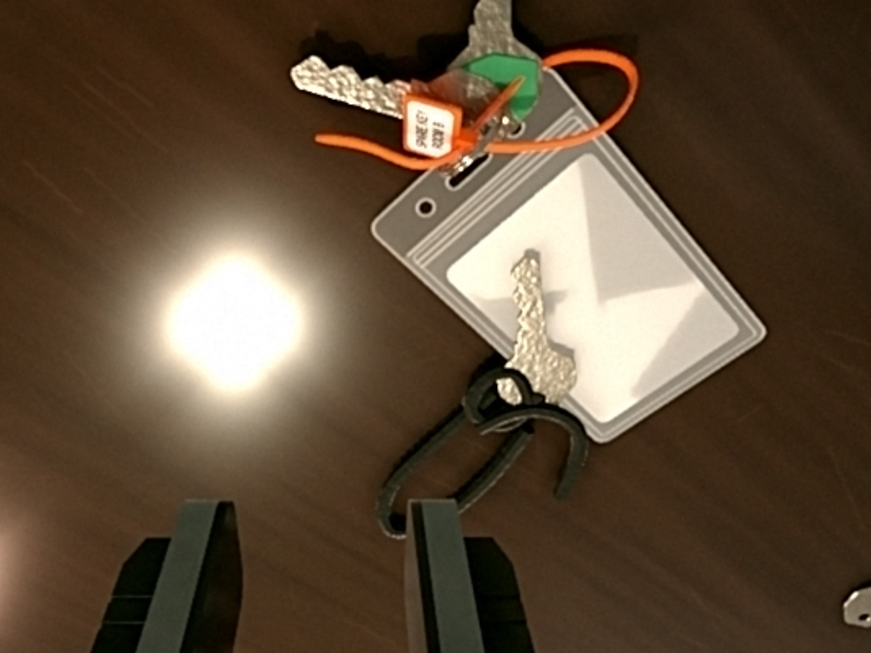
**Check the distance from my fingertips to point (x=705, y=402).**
18.1 centimeters

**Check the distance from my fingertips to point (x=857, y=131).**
18.6 centimeters

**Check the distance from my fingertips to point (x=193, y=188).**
13.0 centimeters

